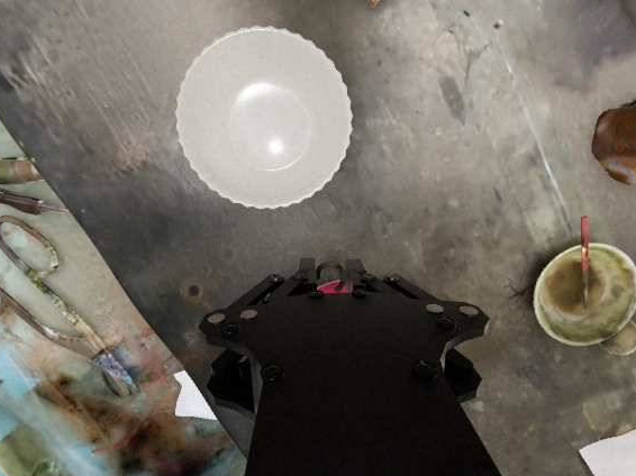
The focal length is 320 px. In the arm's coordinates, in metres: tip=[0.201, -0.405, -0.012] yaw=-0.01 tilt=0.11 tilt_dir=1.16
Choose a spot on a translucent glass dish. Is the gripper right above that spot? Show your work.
Translucent glass dish: at (251, 128)
Going straight down, the gripper lands at: (323, 253)
Offset right in the picture ~ -0.045 m
Offset up in the picture ~ 0.080 m
Picture right, in the arm's axes = (cos(yaw), sin(yaw)) = (cos(-0.01), sin(-0.01)) = (1.000, -0.010)
Picture up, in the arm's axes = (-sin(yaw), cos(yaw)) = (0.010, 1.000)
Move = offset right * picture right + offset up * picture up = -0.045 * (1.000, -0.010) + 0.080 * (0.010, 1.000) = (-0.044, 0.080) m
New position = tip + move = (0.201, -0.405) + (-0.044, 0.080) = (0.157, -0.325) m
Length of the move = sqrt((-0.044)**2 + 0.080**2) = 0.091 m
Lined up (within 0.02 m)? 0.091 >= 0.02, so no
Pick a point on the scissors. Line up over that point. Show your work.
Scissors: at (108, 362)
Going straight down, the gripper lands at: (323, 253)
Offset right in the picture ~ -0.204 m
Offset up in the picture ~ -0.128 m
Picture right, in the arm's axes = (cos(yaw), sin(yaw)) = (cos(-0.01), sin(-0.01)) = (1.000, -0.010)
Picture up, in the arm's axes = (-sin(yaw), cos(yaw)) = (0.010, 1.000)
Move = offset right * picture right + offset up * picture up = -0.204 * (1.000, -0.010) + (-0.128) * (0.010, 1.000) = (-0.205, -0.126) m
New position = tip + move = (0.201, -0.405) + (-0.205, -0.126) = (-0.004, -0.531) m
Length of the move = sqrt((-0.205)**2 + (-0.126)**2) = 0.241 m
Lined up before the move (within 0.02 m)? 0.241 >= 0.02, so no
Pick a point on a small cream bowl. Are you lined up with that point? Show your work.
Small cream bowl: at (565, 309)
Going straight down, the gripper lands at: (323, 253)
Offset right in the picture ~ 0.169 m
Offset up in the picture ~ -0.040 m
Picture right, in the arm's axes = (cos(yaw), sin(yaw)) = (cos(-0.01), sin(-0.01)) = (1.000, -0.010)
Picture up, in the arm's axes = (-sin(yaw), cos(yaw)) = (0.010, 1.000)
Move = offset right * picture right + offset up * picture up = 0.169 * (1.000, -0.010) + (-0.040) * (0.010, 1.000) = (0.169, -0.042) m
New position = tip + move = (0.201, -0.405) + (0.169, -0.042) = (0.370, -0.447) m
Length of the move = sqrt(0.169**2 + (-0.042)**2) = 0.174 m
Lined up (within 0.02 m)? 0.174 >= 0.02, so no
